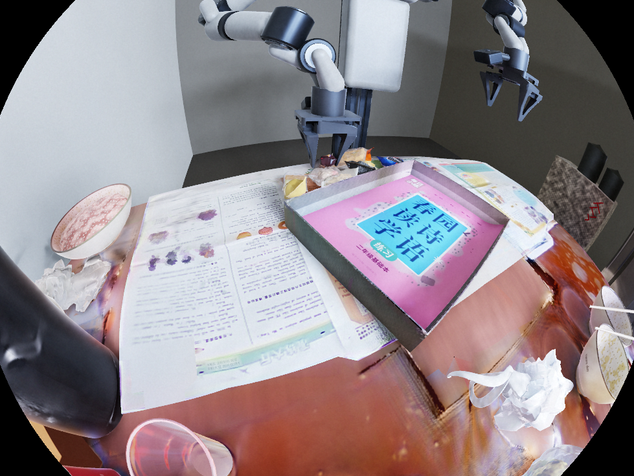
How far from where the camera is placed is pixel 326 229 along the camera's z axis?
313 mm

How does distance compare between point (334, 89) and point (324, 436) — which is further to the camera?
point (334, 89)

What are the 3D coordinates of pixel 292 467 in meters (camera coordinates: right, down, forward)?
(-0.019, 0.180, 0.120)

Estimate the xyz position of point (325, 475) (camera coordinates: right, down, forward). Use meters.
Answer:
(0.007, 0.186, 0.116)

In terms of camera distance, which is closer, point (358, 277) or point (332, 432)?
point (332, 432)

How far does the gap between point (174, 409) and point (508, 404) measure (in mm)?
316

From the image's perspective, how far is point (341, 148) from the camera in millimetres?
385

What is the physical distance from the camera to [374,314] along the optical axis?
8.83 inches

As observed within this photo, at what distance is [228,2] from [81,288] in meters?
0.593

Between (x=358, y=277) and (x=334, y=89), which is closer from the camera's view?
(x=358, y=277)

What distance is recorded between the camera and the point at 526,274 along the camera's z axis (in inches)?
10.72

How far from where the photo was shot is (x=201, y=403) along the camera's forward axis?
0.500 ft

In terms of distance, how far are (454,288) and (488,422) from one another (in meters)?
0.158

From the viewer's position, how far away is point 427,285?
248 millimetres

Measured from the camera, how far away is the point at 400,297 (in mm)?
236

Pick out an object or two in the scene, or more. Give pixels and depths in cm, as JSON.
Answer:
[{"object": "large bowl", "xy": [89, 234], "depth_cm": 23.4}, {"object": "clear plastic cup", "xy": [204, 461], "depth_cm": 11.2}, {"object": "crumpled white plastic bag", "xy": [536, 386], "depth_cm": 11.7}, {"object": "cardboard box lid", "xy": [356, 283], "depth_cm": 22.9}]

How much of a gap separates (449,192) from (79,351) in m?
0.563

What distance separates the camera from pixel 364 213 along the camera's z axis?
0.343m
